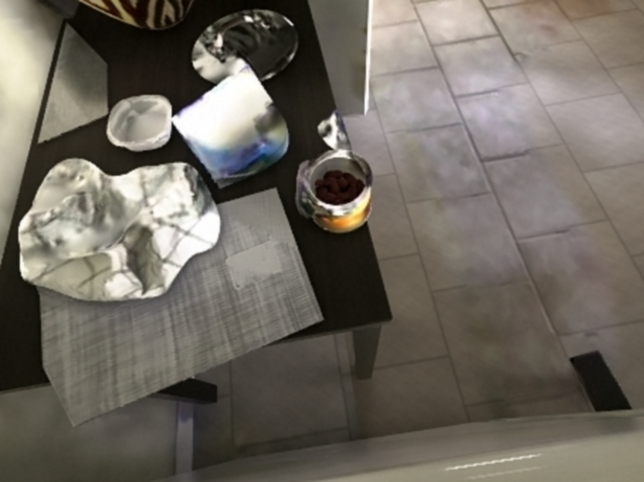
How far from the camera would you say the shiny round disc at 214,51 is (cm)? No need to be exact. Leave out the unit.
68

Any idea how far the shiny round disc at 214,51 is from the plastic tub at 135,118 (cm)? No need to be exact. Leave out the unit.
17

Determine whether the plastic tub is narrower than 5.7cm. (yes/no)
no

